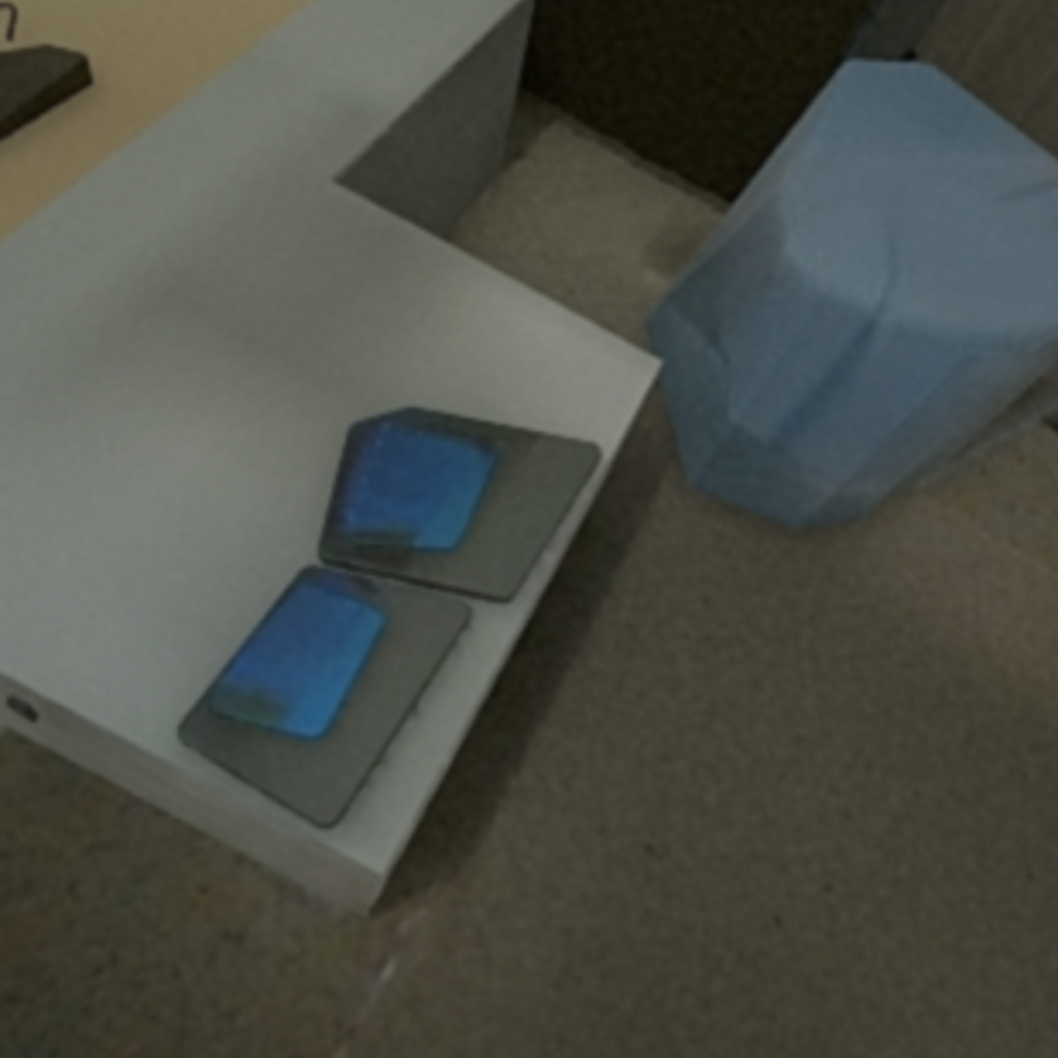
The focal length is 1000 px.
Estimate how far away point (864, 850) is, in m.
1.032
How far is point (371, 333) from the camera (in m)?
0.826
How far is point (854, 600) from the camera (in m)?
1.176
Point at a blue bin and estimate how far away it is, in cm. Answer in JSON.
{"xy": [950, 224], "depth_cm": 96.0}
